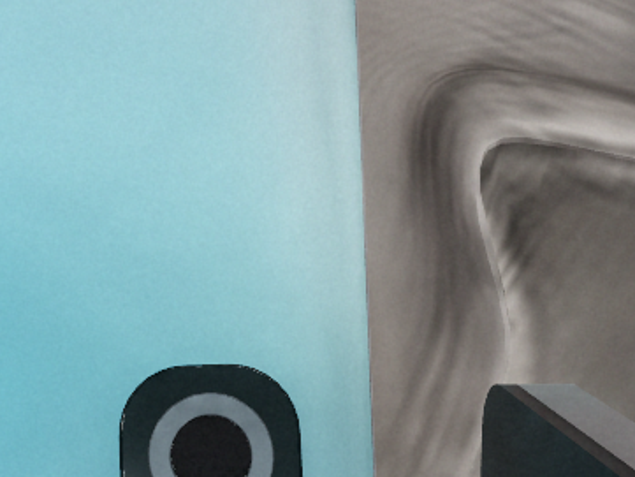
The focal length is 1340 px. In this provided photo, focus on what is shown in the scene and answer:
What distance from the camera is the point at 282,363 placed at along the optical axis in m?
0.141

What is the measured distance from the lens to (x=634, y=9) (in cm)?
26.4

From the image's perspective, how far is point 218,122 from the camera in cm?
14.4

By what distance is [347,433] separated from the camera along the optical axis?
0.466ft

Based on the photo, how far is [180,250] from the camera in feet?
0.464

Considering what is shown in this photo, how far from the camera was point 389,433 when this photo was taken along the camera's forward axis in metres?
0.237

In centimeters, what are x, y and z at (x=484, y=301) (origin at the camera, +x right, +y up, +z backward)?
(2.7, -1.1, -23.3)

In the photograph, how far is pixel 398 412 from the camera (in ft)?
0.779

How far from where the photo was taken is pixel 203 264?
0.141 meters

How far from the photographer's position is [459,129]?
0.777 ft

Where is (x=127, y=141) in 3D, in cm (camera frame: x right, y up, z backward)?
(-2.0, 1.0, -14.2)

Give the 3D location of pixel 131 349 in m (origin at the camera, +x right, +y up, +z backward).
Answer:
(-0.019, -0.012, -0.139)
